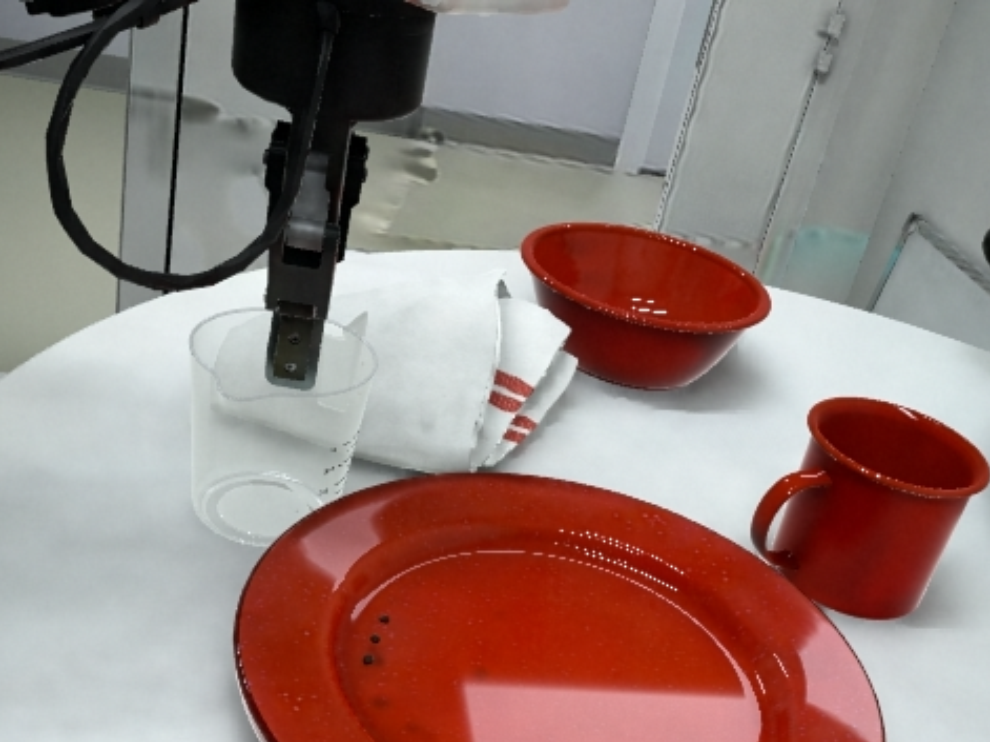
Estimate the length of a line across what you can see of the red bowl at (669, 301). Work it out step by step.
Physical size: about 13.4 cm
Edges: (531, 282), (741, 334)
Apparent size = sqrt((741 - 531)^2 + (334 - 282)^2) = 216 px
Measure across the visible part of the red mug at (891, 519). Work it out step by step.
Physical size: about 8.0 cm
Edges: (798, 468), (945, 549)
Apparent size = sqrt((945 - 798)^2 + (549 - 468)^2) = 168 px
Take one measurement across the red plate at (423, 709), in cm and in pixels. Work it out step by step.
Physical size: about 25.6 cm
Edges: (239, 690), (873, 690)
Apparent size = 873 - 239 = 634 px
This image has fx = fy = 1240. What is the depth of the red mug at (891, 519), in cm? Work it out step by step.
Distance from the camera = focal length * physical size / apparent size = 1240 * 8.0 / 168 = 59.0 cm
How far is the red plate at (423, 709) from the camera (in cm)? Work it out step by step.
Distance from the camera = focal length * physical size / apparent size = 1240 * 25.6 / 634 = 50.1 cm
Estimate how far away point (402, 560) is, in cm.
55.0
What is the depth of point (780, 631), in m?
0.54
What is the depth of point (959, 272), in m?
1.72
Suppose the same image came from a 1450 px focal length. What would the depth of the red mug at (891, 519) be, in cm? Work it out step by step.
Distance from the camera = focal length * physical size / apparent size = 1450 * 8.0 / 168 = 69.0 cm
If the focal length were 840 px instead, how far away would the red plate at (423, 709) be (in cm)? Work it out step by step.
Distance from the camera = focal length * physical size / apparent size = 840 * 25.6 / 634 = 33.9 cm
